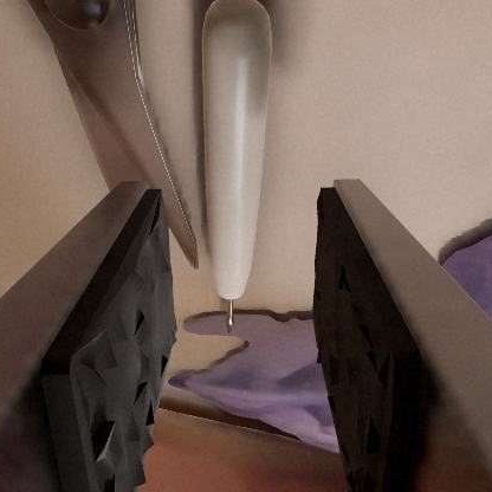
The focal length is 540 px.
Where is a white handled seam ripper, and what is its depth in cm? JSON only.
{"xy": [235, 66], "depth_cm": 8.0}
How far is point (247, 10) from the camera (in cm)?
7.6
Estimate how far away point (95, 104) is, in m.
0.09
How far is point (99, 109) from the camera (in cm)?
9.0
